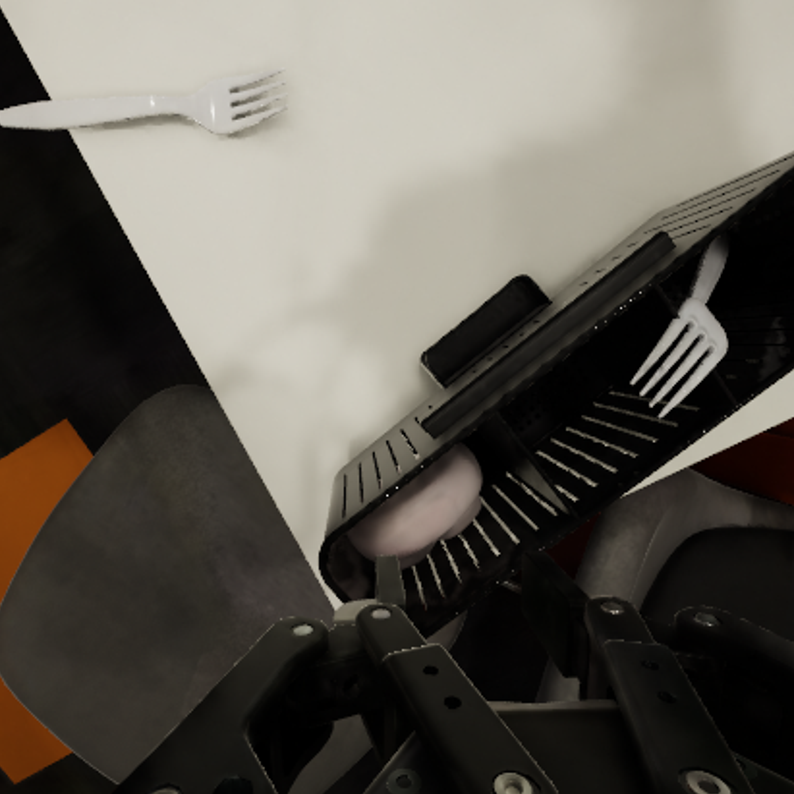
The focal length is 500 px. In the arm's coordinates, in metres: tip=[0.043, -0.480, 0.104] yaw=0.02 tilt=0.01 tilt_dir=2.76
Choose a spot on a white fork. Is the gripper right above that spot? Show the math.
White fork: pixel (211, 111)
Going straight down, the gripper lands at: (434, 526)
Offset right in the picture ≈ -0.107 m
Offset up in the picture ≈ 0.204 m
Picture right, in the arm's axes = (cos(yaw), sin(yaw)) = (cos(0.02), sin(0.02)) = (1.000, 0.020)
Picture up, in the arm's axes = (-sin(yaw), cos(yaw)) = (-0.020, 1.000)
Move = offset right × picture right + offset up × picture up = -0.107 × (1.000, 0.020) + 0.204 × (-0.020, 1.000) = (-0.111, 0.202) m
Goal = tip + move = (0.043, -0.480) + (-0.111, 0.202) = (-0.068, -0.278) m
Distance to move = √((-0.111)² + 0.202²) = 0.230 m
Lined up (within 0.02 m)? 0.230 ≥ 0.02, so no
